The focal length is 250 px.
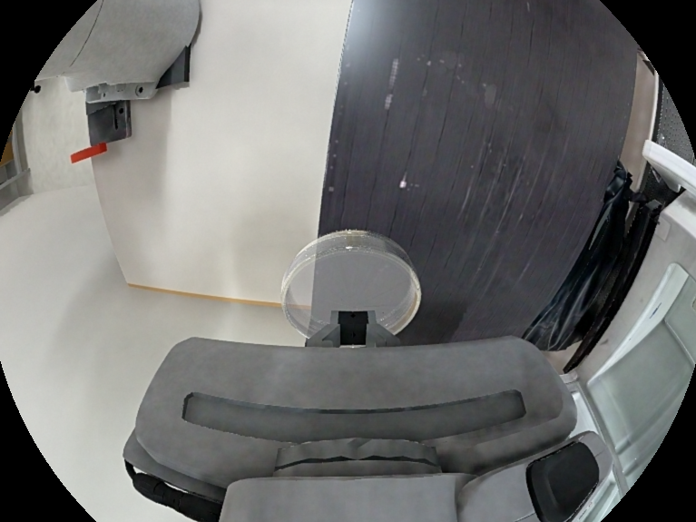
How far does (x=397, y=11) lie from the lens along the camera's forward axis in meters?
0.08

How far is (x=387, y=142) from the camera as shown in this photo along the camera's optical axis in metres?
0.12

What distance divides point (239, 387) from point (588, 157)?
0.27 m

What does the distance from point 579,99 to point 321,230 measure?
213 millimetres

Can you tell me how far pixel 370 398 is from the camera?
0.287 ft

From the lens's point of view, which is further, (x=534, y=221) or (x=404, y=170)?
(x=534, y=221)

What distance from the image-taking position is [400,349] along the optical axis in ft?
0.37

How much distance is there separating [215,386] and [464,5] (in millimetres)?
227

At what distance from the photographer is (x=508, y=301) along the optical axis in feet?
0.66

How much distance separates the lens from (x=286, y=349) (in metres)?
0.11

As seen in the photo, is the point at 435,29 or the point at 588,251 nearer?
the point at 435,29

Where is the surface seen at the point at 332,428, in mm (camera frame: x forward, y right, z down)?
(76, -6, 61)

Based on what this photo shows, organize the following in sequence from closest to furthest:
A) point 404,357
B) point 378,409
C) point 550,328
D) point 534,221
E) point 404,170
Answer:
point 378,409 < point 404,357 < point 404,170 < point 534,221 < point 550,328

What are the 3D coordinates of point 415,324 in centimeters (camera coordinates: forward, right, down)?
(20.7, 5.8, 5.5)

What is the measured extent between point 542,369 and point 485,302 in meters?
0.12

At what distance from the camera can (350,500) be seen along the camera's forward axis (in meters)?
0.03

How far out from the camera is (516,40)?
3.18 inches
